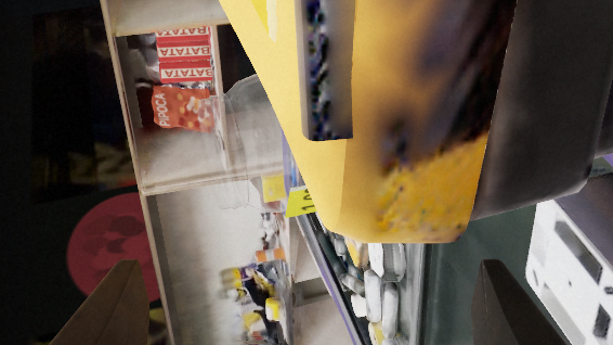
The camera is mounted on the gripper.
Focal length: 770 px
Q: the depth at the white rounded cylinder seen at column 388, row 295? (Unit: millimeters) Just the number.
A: 807
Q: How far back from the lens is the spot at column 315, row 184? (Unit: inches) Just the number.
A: 5.1
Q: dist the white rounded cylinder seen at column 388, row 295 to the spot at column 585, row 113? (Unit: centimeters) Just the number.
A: 69.5
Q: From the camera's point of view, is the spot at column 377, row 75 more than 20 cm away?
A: no
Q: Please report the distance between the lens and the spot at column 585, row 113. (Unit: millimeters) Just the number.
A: 127
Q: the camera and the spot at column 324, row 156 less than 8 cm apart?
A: no
